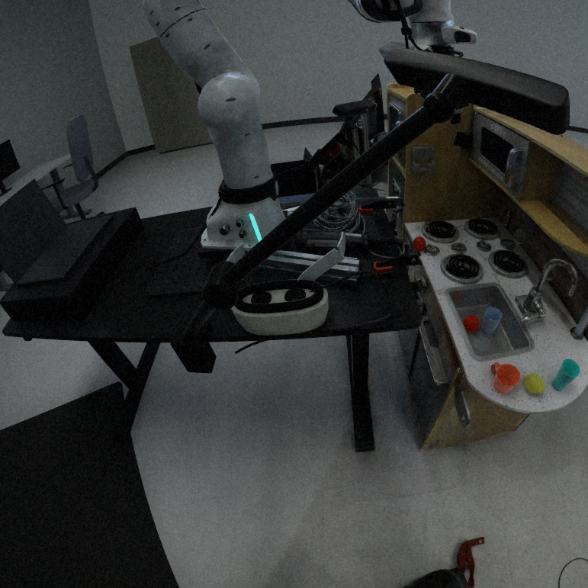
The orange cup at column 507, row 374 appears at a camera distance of 59 cm.
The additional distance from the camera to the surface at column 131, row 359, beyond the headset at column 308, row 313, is 97 cm.
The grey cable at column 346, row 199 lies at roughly 87 cm from the camera.
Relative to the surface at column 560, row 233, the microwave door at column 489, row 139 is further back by 21 cm.
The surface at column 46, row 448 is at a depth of 115 cm.
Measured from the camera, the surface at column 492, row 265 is 85 cm away.
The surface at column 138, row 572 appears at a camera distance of 78 cm.
